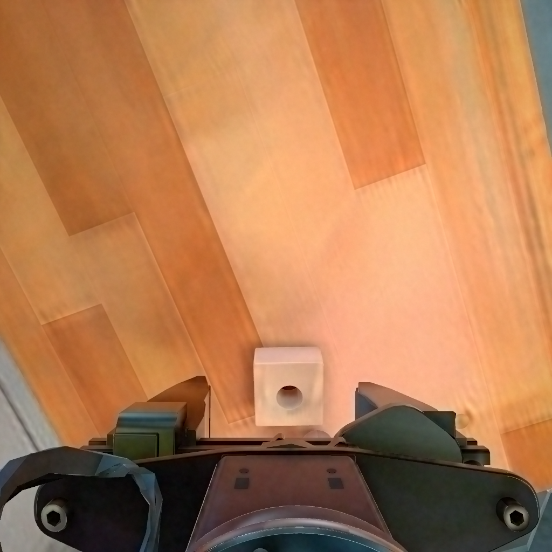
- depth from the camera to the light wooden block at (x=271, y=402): 7.5 in
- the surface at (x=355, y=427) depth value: 4.0 in
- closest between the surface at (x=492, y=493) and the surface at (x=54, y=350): the surface at (x=492, y=493)
